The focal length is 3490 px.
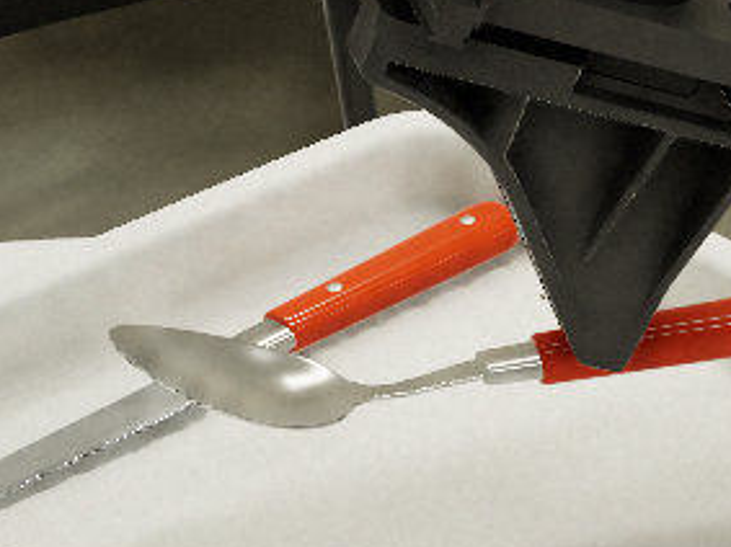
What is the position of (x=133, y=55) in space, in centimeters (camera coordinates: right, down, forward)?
(-18.6, -17.4, 279.5)

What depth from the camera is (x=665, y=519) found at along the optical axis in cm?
88.1

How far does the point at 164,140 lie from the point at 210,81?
0.335 feet

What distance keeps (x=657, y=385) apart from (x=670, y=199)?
0.112m

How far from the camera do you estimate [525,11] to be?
2.549ft

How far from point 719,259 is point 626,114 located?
152 millimetres

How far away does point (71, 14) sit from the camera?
264.7 centimetres

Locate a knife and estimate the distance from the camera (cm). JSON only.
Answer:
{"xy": [435, 264], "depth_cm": 98.4}

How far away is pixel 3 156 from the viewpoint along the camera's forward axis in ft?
8.716

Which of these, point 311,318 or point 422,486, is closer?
point 422,486

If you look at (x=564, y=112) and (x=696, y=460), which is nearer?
(x=564, y=112)

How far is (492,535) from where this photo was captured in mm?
880

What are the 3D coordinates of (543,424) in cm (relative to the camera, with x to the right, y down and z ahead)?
(4.7, 4.0, 92.4)

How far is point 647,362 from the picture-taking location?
86.5 centimetres

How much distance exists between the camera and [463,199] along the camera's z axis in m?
1.024

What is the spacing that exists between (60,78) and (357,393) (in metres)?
1.929

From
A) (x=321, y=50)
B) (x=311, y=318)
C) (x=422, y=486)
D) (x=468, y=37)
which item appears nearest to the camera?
(x=468, y=37)

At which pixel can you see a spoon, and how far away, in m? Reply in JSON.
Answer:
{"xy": [269, 390], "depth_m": 0.862}

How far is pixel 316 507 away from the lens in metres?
0.896
